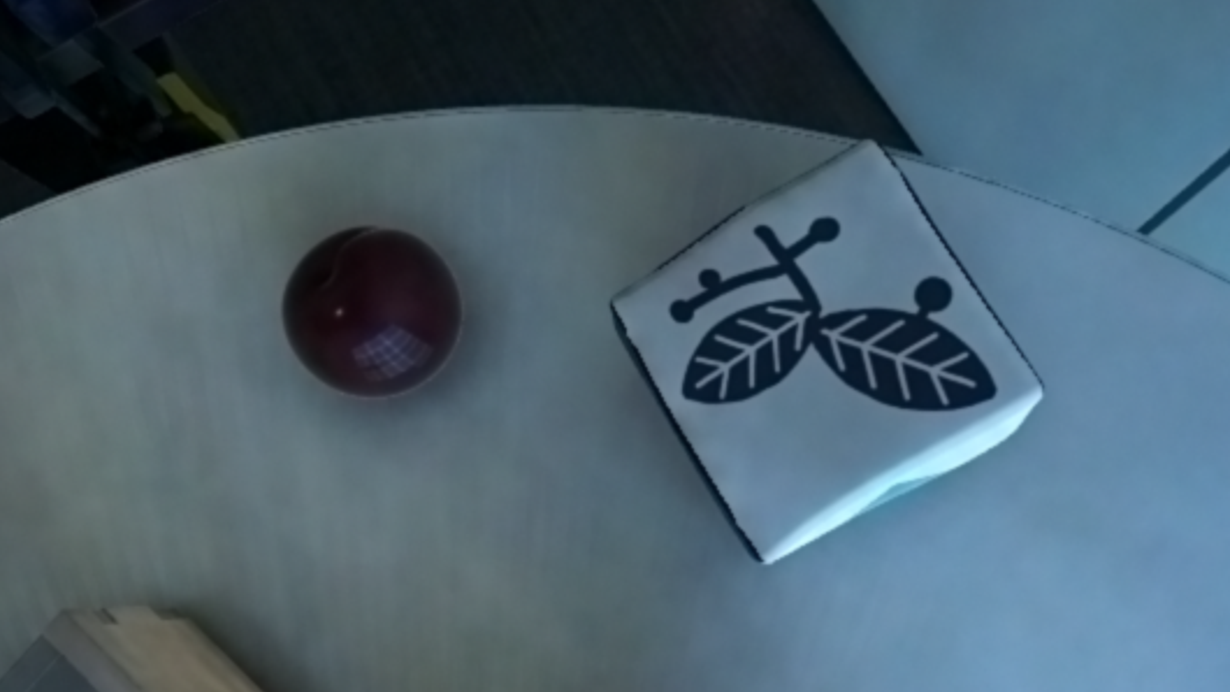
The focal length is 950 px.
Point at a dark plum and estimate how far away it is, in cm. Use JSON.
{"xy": [388, 307], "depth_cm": 27.2}
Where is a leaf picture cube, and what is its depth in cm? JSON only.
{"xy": [834, 277], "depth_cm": 22.7}
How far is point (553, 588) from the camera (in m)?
0.30
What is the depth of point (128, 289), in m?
0.33
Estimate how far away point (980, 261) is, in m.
0.31
